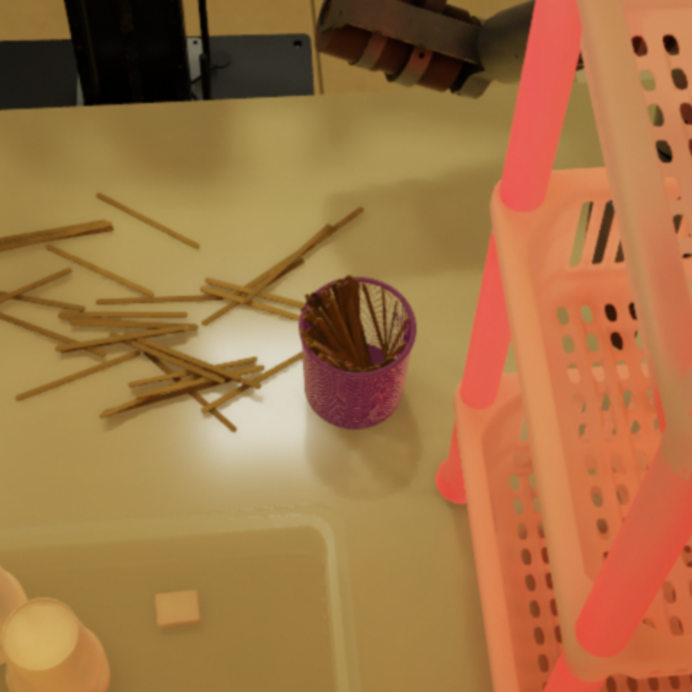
[request] What's the distance to the wooden sticks at column 337, row 332 from the camera position, in m? Round it.
[reply] about 1.16 meters
[request] Pick the nearer of the small flat square block at column 184, row 601 and the pink plastic basket rack at column 608, row 604.
[reply] the pink plastic basket rack
[request] What is the Euclidean distance between the pink plastic basket rack at column 608, row 604 and the small flat square block at column 184, row 601, in m? Round it.
[reply] about 0.53 meters
